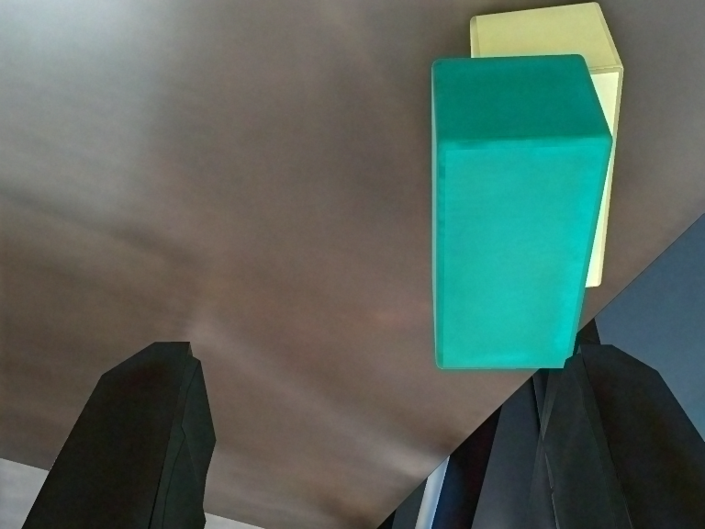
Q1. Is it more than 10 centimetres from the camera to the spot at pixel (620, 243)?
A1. yes

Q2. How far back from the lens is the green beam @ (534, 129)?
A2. approx. 13.1 centimetres

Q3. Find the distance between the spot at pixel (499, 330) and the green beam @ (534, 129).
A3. approx. 4.7 centimetres

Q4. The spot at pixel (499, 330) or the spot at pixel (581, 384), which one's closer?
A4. the spot at pixel (581, 384)

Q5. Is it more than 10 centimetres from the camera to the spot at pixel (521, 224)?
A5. yes

